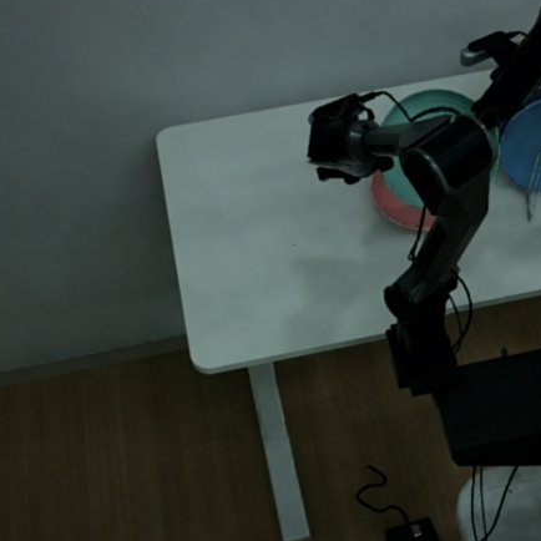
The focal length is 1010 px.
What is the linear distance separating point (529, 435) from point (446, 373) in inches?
5.96

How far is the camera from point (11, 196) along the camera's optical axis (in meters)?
2.139

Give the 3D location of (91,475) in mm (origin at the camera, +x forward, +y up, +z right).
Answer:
(2432, -491, -428)

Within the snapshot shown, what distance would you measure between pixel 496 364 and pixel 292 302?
1.342 feet

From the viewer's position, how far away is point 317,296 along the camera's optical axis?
5.771 feet

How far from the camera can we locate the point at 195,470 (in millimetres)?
2411

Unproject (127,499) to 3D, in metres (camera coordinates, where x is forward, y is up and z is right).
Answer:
(2.382, -0.539, -0.336)

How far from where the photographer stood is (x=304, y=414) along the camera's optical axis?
247.8 cm

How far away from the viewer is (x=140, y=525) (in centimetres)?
233.5

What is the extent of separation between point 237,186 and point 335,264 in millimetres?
273

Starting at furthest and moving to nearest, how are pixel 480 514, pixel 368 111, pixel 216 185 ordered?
pixel 216 185 > pixel 480 514 > pixel 368 111

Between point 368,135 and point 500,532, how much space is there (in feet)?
2.781

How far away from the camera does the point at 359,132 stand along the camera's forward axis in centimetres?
130.6

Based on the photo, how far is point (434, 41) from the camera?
2.017 metres

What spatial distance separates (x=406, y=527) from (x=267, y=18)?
3.681ft

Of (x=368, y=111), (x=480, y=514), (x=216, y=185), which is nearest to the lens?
(x=368, y=111)

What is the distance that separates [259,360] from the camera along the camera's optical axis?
66.71 inches

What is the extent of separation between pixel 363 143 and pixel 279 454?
1.239 m

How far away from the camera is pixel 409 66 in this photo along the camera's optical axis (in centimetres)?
205.4

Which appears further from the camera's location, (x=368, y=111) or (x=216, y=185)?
(x=216, y=185)

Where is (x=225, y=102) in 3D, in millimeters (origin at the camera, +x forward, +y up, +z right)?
(2046, 331, -88)
